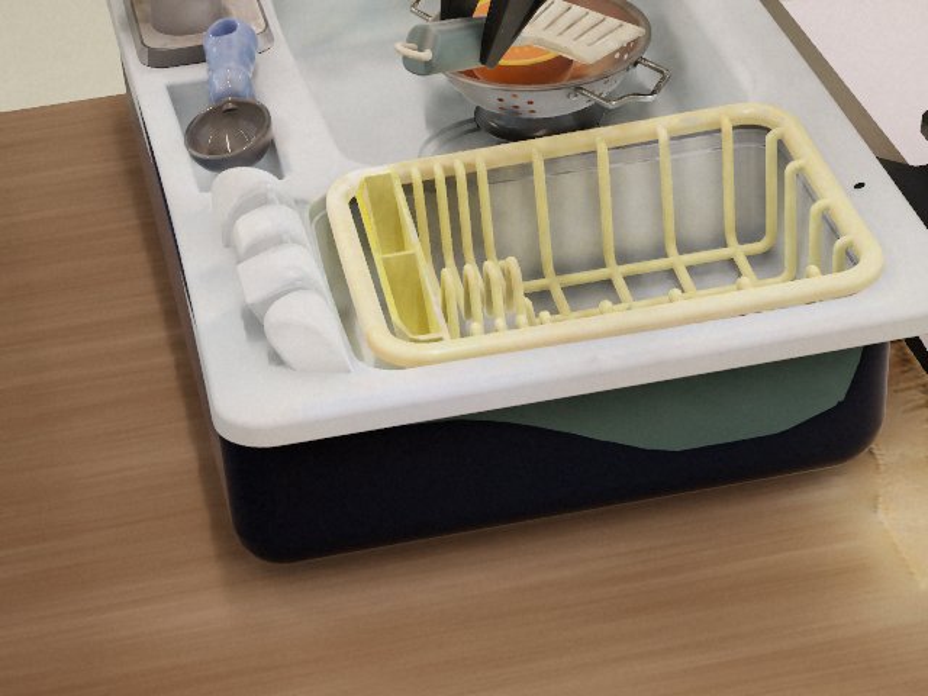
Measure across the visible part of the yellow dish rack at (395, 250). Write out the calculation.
Real size ≈ 18.9 cm
Opposite edges: (345, 278), (844, 191)
Size in the image = √((844 - 345)² + (278 - 191)²) = 507 px
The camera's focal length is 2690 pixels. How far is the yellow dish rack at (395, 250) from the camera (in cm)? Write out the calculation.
Distance = focal length · real size / size in the image = 2690 · 18.9 / 507 = 100.3 cm
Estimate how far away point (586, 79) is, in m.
1.138
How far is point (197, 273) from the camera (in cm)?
98.7
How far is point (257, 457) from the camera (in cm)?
93.5
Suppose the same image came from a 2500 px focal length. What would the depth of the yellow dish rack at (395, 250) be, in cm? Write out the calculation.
Distance = focal length · real size / size in the image = 2500 · 18.9 / 507 = 93.2 cm
